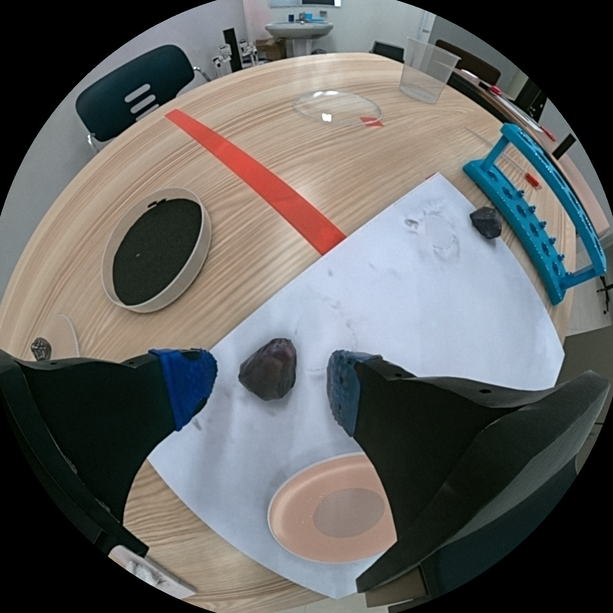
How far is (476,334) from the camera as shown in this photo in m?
0.107

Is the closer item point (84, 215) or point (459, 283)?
point (459, 283)

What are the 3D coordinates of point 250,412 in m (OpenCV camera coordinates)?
(-0.028, 0.053, 0.099)

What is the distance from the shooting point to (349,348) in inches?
4.19

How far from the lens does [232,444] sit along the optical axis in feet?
0.308

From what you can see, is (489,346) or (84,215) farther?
(84,215)

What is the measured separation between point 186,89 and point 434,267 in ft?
5.421

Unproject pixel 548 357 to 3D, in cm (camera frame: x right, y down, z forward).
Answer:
(20.7, 4.3, 10.1)

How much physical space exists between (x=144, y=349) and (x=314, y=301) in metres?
0.106

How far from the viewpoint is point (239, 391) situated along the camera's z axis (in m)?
0.101

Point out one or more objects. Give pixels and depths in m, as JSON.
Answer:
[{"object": "dark gray mineral", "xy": [485, 227], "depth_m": 0.118}, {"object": "clear cup", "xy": [410, 84], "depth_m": 0.166}, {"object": "empty clear dish", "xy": [334, 109], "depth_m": 0.154}, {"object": "dark brown mineral", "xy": [270, 381], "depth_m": 0.086}, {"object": "blue tube rack", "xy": [532, 241], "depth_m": 0.116}]

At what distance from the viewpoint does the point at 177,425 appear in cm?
6.1

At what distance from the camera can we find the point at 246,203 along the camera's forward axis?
0.130m

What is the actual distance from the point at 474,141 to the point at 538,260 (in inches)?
6.97

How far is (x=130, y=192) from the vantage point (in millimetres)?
139

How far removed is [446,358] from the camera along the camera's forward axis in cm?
10.4

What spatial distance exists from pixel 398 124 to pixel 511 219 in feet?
0.482
